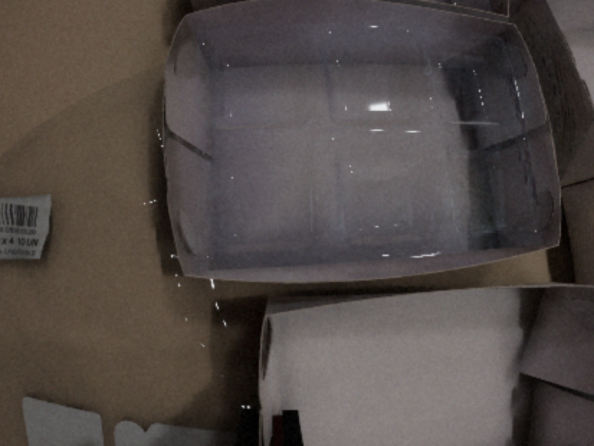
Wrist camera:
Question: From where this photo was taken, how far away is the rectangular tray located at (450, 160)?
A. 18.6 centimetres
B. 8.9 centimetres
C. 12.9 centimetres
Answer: C. 12.9 centimetres

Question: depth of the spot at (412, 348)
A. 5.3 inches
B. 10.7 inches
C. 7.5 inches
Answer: A. 5.3 inches

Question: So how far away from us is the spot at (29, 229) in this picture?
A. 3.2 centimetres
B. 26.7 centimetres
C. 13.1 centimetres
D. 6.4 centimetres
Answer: C. 13.1 centimetres

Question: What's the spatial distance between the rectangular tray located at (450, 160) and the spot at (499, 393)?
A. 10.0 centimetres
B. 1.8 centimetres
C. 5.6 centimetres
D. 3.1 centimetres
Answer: A. 10.0 centimetres

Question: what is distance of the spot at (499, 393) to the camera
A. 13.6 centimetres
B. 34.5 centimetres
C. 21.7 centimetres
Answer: A. 13.6 centimetres

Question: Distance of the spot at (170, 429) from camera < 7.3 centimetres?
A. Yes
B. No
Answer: B. No

